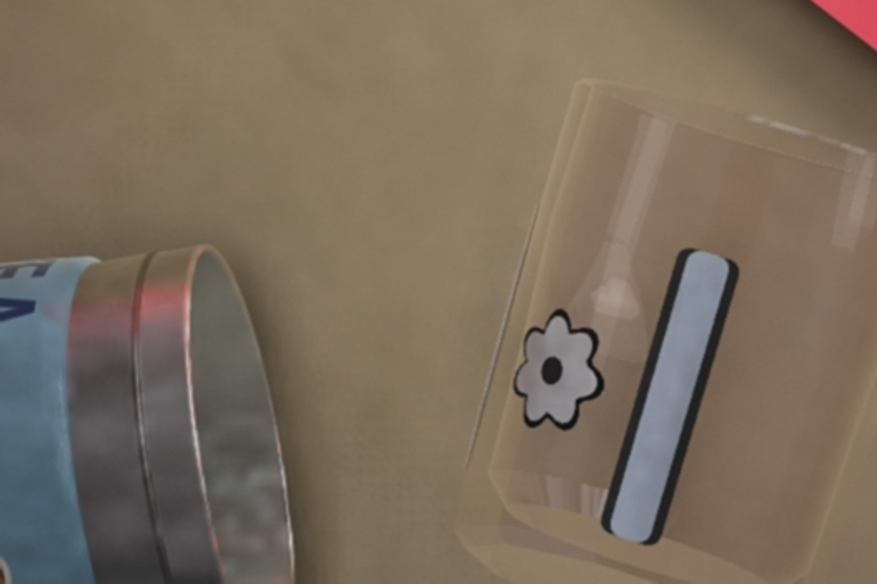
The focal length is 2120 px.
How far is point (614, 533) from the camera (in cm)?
34.2
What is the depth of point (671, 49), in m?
0.41
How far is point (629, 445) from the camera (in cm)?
34.3
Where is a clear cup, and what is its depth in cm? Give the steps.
Location: (743, 453)
Edges: (505, 309), (876, 423)
Size in the image = √((876 − 505)² + (423 − 309)²) = 388 px
Physical size ≈ 6.7 cm
Distance = focal length × physical size / size in the image = 2120 × 6.7 / 388 = 36.6 cm
